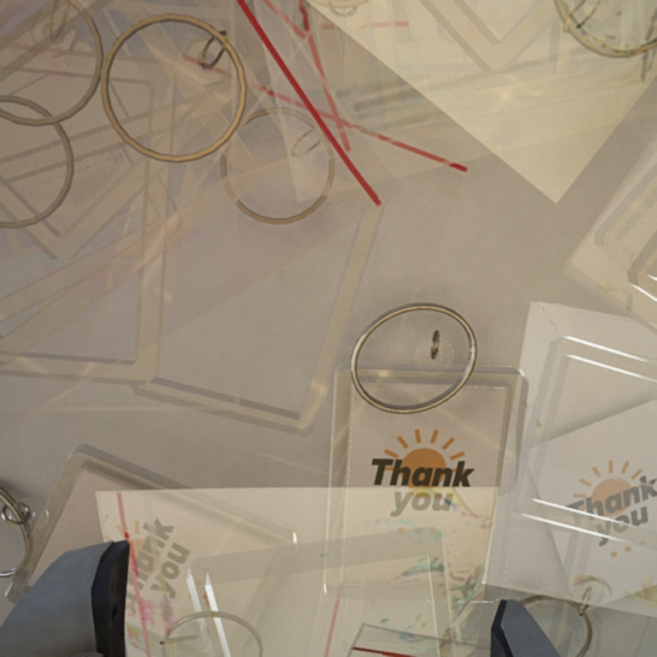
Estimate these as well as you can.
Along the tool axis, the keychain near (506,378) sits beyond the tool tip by 0.3 inches.
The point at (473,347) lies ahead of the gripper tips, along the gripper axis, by 0.3 inches.
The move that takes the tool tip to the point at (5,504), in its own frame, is 3.0 inches left, 0.8 inches up and 0.4 inches forward.
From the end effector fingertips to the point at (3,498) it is 3.1 inches.
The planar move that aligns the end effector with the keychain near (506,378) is 1.7 inches right and 2.1 inches up.
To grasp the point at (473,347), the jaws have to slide right.
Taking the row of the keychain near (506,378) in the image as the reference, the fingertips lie below it.
